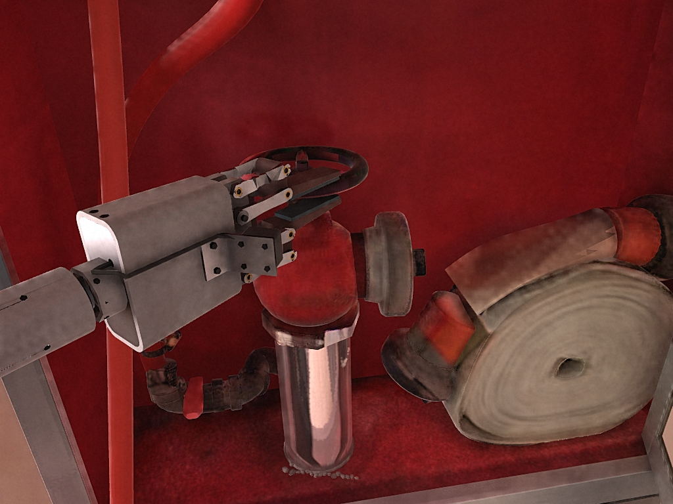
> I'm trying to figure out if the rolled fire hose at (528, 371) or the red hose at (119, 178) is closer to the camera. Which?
The red hose.
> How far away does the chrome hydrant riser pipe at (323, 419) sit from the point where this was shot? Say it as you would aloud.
Fifty-eight centimetres.
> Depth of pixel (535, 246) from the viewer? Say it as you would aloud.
Fifty-seven centimetres.
